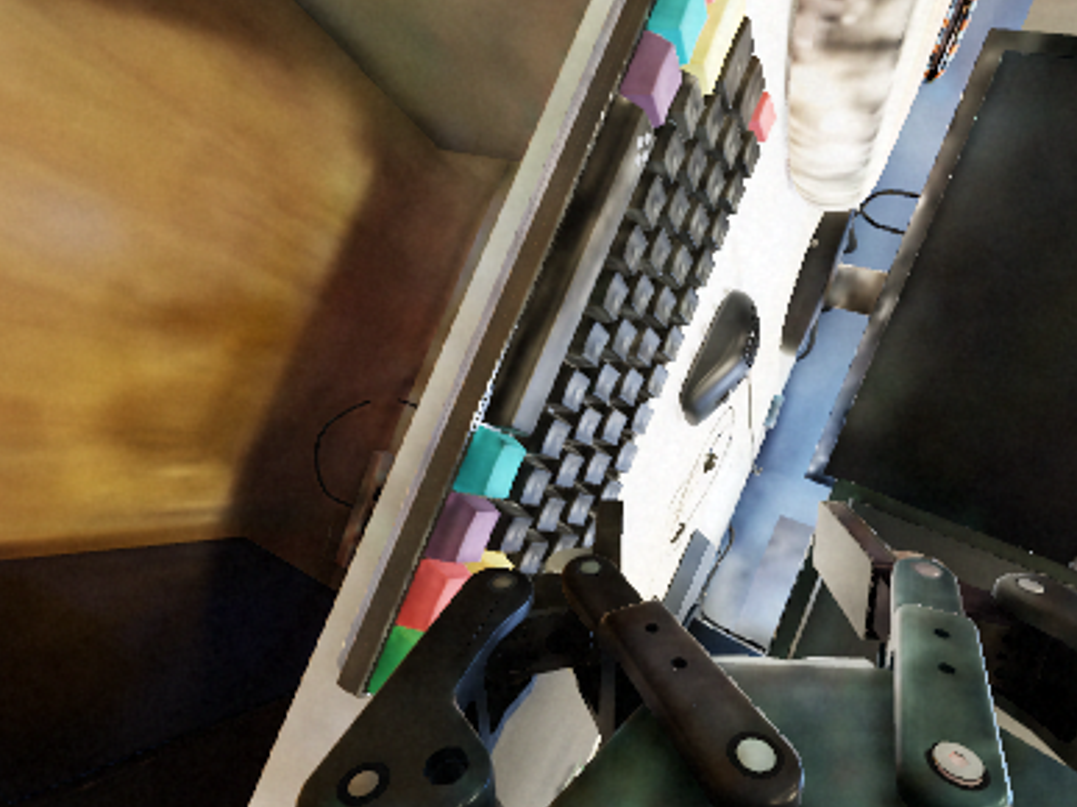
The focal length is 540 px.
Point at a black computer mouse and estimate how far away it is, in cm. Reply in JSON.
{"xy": [711, 388], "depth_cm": 40.1}
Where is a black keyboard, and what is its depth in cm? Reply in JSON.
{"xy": [649, 148], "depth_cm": 18.9}
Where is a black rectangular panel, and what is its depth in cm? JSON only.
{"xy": [1006, 371], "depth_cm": 64.0}
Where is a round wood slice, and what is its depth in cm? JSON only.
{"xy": [864, 73], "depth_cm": 33.6}
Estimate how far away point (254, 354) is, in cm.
85.8
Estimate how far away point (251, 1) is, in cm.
69.6
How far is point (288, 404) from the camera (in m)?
0.938
